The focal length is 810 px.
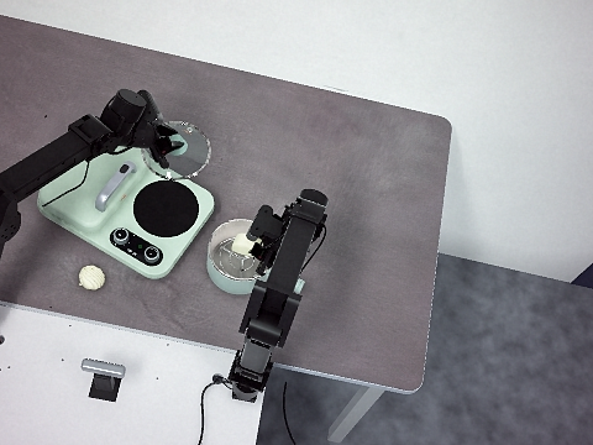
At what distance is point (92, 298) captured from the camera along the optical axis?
1.839 metres

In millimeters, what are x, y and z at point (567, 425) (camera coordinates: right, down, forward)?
(885, 663, 2677)

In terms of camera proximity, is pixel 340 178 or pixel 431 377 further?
pixel 431 377

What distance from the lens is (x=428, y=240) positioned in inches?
80.34

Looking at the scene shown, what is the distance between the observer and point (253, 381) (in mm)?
1724

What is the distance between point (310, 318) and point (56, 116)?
32.37 inches

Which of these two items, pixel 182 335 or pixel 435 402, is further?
pixel 435 402

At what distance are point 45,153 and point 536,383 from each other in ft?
6.161

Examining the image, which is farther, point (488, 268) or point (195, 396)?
point (488, 268)

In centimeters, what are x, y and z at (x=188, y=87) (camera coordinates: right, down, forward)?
(-28.7, -35.9, 215.0)

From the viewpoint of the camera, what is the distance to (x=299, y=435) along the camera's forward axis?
8.299 feet

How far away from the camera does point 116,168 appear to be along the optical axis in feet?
6.226

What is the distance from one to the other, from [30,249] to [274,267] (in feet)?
2.343

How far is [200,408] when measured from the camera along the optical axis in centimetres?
176.1

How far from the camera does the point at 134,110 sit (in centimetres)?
162.0

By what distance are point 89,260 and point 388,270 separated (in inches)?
28.09

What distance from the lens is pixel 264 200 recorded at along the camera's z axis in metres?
2.024

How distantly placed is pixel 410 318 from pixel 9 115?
1114 millimetres

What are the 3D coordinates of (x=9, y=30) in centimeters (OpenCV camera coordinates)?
(-76.6, -51.2, 215.0)

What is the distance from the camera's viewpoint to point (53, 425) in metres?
1.698

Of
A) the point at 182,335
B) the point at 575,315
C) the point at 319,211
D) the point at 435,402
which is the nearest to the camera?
the point at 319,211

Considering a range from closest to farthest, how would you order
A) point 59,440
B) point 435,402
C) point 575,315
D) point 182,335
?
point 59,440 < point 182,335 < point 435,402 < point 575,315

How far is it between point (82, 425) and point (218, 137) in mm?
793
